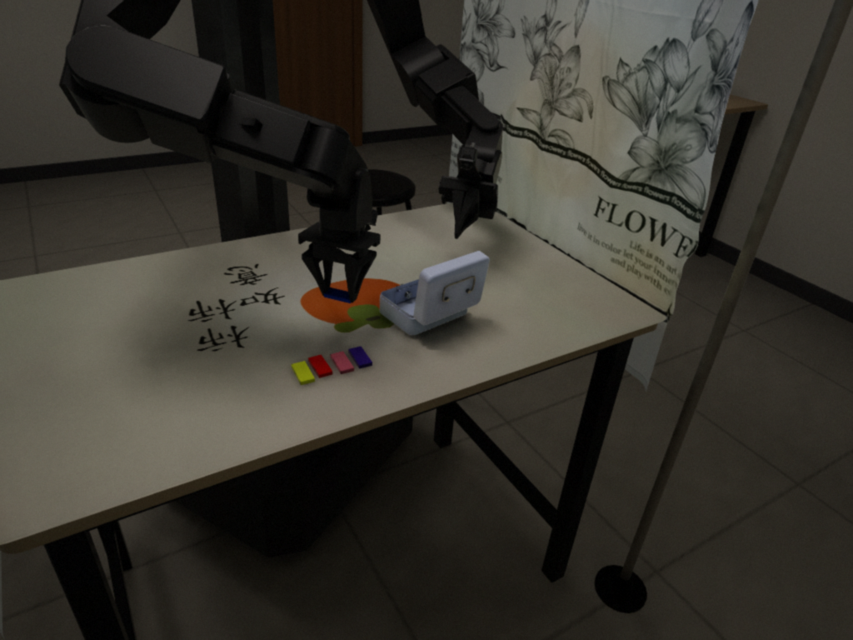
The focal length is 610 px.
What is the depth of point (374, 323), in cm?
98.7
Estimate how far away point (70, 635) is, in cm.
126.9
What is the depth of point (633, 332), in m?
1.03
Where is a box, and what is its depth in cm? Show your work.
Pixel: (456, 288)
Endpoints: (384, 316), (486, 274)
Size in pixels = sqrt((486 - 384)^2 + (316 - 274)^2) = 110 px
Actual size: about 17.8 cm
Depth = focal length * actual size / size in pixels = 610 * 17.8 / 110 = 98.7 cm
